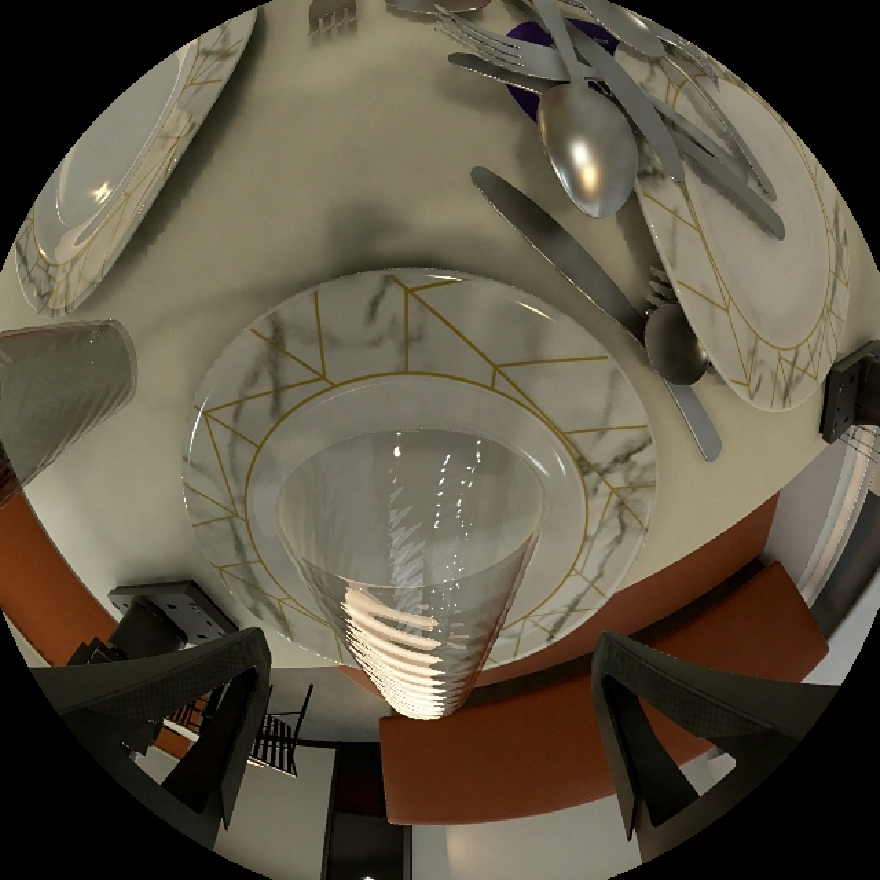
gripper advance to level with the silver spoon at pixel (576,132) ... 15 mm
the silver spoon at pixel (576,132) above/below tool axis (wrist cam) ... up 158 mm
Image-frame vertical shift to point the fingers at the silver knife at pixel (506,197) ... up
fingertip distance (the clear ribbed glass at pixel (349,521)) ... 75 mm
the silver spoon at pixel (576,132) side-to-side offset relative to the gripper ... right 48 mm
finger alignment to the spot at (751,418) ... right 211 mm; up 63 mm
move to the spot at (411,116) in tool frame ... left 8 mm; up 192 mm; forward 43 mm
end effector centering move for the spot at (538,87) ... right 39 mm; up 187 mm
